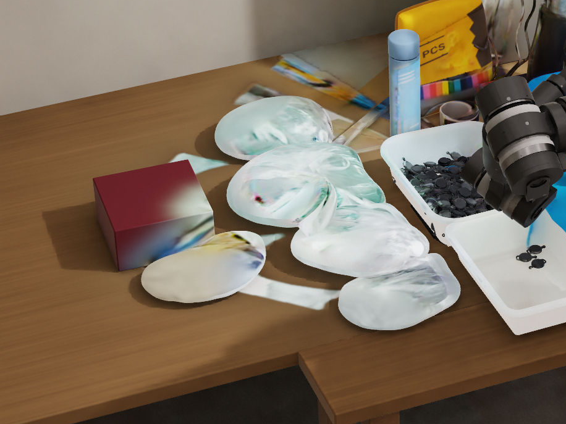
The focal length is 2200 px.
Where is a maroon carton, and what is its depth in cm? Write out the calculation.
Location: (162, 218)
Opposite edges: (100, 225), (209, 204)
Size in pixels = sqrt((209 - 100)^2 + (225 - 204)^2) = 111 px
True size ≈ 23.4 cm
Distance from the camera = focal length * true size / size in pixels = 2200 * 23.4 / 111 = 463.8 cm
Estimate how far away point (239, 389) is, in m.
5.183
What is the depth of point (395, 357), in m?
4.111
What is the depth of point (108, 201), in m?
4.379
